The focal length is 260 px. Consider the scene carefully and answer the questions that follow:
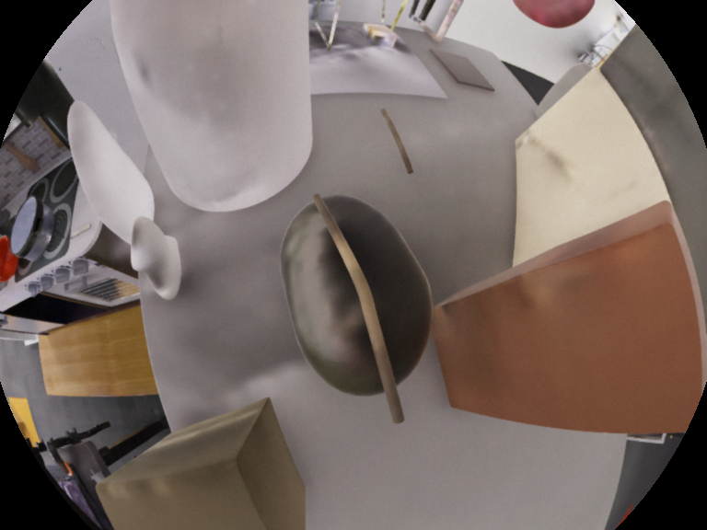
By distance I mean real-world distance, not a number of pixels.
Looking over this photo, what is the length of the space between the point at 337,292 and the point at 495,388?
79 millimetres

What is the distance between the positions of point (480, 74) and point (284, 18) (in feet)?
0.92

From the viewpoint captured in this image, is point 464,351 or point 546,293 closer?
point 546,293

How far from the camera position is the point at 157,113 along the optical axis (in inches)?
2.59

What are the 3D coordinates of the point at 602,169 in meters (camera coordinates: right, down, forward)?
(0.144, -0.055, 0.091)

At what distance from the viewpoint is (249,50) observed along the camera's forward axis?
0.06 m

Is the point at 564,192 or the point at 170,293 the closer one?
the point at 170,293

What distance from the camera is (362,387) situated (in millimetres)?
61

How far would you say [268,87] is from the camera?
0.259ft

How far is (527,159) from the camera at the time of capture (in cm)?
17.4

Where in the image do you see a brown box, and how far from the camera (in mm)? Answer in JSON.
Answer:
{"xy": [503, 335], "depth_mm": 80}

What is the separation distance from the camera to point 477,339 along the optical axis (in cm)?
9.6

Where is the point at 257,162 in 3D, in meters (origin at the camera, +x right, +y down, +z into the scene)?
(-0.045, -0.048, 0.108)

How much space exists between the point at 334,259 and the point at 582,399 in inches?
3.48

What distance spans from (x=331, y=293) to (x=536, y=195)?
0.17 meters

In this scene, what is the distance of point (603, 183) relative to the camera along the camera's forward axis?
89 millimetres

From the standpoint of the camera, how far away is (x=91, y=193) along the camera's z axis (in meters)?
0.06

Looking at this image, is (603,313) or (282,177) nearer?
(603,313)
